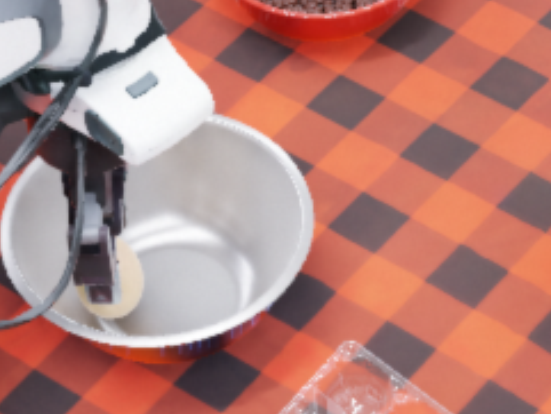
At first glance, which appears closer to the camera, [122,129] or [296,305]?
[122,129]

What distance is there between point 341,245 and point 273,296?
134mm

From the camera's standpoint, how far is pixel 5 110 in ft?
5.398

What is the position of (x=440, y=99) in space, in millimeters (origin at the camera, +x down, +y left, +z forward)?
(-75, -115, 1929)

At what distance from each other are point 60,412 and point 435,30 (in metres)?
0.414

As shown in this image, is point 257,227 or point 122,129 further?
point 257,227

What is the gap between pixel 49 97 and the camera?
63.87 inches

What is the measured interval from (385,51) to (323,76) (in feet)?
0.163

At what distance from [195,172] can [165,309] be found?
96 mm

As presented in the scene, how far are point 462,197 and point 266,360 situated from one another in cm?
18.8

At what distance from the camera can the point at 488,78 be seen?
194.0cm

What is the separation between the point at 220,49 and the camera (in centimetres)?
197.1

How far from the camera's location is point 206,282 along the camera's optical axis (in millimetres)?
1829

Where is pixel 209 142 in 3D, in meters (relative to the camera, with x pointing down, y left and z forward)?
(-0.042, 0.044, 1.832)

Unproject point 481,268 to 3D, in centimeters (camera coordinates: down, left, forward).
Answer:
(4.1, -13.6, 182.7)

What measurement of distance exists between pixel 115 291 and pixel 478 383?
0.781 feet

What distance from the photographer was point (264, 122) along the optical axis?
1923 millimetres

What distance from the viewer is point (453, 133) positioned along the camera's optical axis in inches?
75.11

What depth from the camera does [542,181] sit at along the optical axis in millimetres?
1875

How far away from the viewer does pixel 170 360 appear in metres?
1.752
